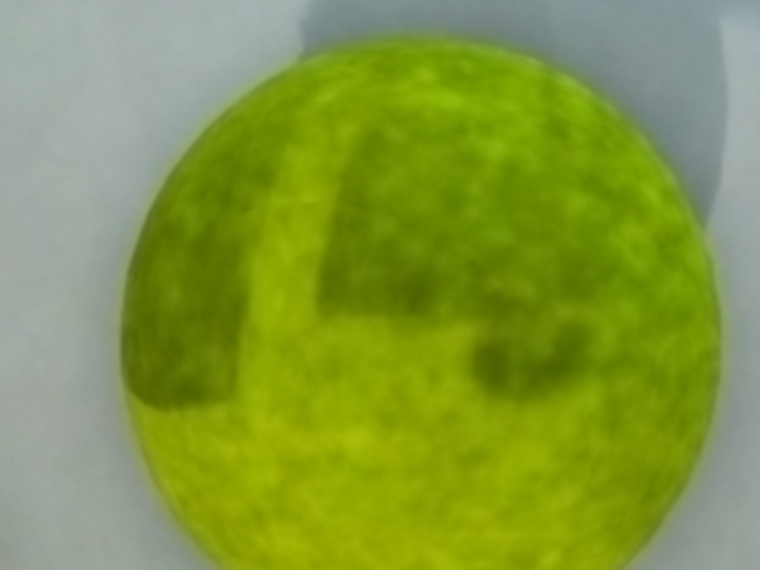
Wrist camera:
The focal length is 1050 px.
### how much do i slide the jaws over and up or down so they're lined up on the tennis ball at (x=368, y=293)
0.006 metres to the left / 0.013 metres up

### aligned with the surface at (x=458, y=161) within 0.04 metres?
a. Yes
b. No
a. Yes

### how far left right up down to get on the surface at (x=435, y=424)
0.001 metres to the left / 0.004 metres up

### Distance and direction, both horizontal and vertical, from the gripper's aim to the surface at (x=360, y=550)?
0.007 metres to the left / 0.008 metres down

